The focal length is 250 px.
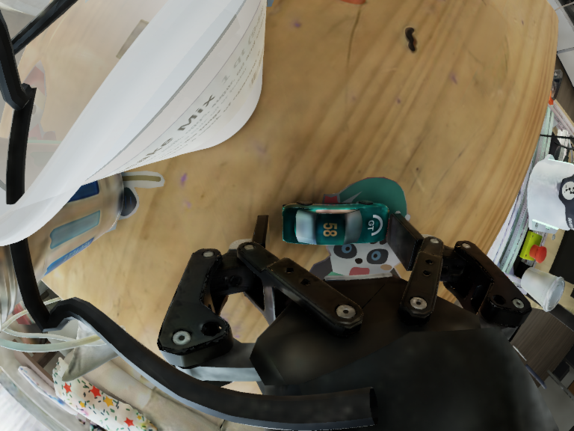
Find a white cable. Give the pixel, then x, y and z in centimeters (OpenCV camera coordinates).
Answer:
[74, 342], at (-9.9, 5.9, 7.7)

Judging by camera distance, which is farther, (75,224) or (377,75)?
(377,75)

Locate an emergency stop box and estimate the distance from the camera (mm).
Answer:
(534, 242), 404 mm

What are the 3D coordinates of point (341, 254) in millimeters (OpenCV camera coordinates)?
(38, 27, 171)

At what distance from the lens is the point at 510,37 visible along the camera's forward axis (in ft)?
0.42

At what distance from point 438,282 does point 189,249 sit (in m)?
0.15

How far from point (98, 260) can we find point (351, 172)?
21.0 cm

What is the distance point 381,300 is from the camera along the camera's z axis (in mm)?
84

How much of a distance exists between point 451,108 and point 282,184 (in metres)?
0.14

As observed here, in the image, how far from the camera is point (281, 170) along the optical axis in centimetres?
15.6

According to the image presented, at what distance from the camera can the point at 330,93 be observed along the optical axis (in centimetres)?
14.5

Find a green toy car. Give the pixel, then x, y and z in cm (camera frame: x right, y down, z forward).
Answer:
(311, 221), at (1.4, 0.3, 14.5)

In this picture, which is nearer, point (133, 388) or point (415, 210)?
point (415, 210)

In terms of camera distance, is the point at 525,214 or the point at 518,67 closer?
the point at 518,67

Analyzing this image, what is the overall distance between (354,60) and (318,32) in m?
0.03

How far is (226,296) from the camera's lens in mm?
117

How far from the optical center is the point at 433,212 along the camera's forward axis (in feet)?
0.54

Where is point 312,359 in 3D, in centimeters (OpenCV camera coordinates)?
(0.7, 4.0, 6.2)

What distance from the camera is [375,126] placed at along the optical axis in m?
0.15

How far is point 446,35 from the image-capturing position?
13.2cm
